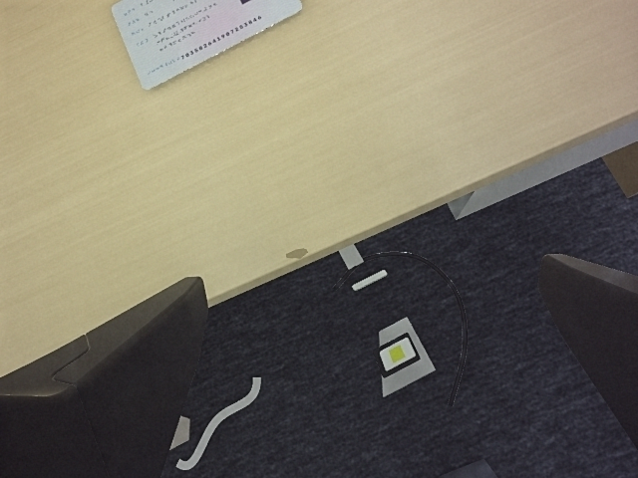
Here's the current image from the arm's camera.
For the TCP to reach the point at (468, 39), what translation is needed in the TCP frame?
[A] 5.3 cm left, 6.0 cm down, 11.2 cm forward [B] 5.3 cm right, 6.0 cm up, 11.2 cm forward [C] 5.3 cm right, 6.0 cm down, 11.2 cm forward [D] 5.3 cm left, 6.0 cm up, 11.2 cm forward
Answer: B
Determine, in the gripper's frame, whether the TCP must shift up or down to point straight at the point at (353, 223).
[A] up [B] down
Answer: B
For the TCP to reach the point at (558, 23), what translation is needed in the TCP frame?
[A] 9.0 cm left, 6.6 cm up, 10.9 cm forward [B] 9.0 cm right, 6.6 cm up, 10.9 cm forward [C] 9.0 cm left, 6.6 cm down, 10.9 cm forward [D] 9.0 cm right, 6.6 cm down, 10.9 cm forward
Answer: B
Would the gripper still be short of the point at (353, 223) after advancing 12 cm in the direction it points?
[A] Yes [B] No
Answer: B
